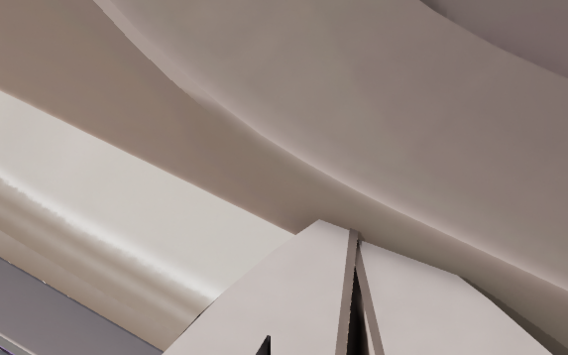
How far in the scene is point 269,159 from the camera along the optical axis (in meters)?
0.092

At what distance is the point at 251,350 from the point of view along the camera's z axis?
0.266 feet

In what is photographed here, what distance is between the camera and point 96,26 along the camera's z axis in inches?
3.66

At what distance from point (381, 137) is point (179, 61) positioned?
0.054 feet

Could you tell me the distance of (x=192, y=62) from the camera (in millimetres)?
92

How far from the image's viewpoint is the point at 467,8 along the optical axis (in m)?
0.131

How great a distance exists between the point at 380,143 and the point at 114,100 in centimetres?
2.2

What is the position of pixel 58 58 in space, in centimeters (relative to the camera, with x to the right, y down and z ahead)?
(-1.8, -1.0, 9.8)

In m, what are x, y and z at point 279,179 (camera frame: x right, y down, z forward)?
(0.000, 0.000, 0.093)

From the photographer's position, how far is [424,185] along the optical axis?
90 mm

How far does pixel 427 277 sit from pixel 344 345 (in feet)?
0.034

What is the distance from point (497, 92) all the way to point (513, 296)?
1.9 centimetres

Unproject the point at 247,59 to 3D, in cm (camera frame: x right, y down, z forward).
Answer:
(-0.3, -0.9, 9.4)

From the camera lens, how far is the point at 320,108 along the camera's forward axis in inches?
3.68

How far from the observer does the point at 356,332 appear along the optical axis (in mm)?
90

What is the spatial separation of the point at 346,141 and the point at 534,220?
0.050ft

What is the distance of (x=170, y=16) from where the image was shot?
0.304 feet
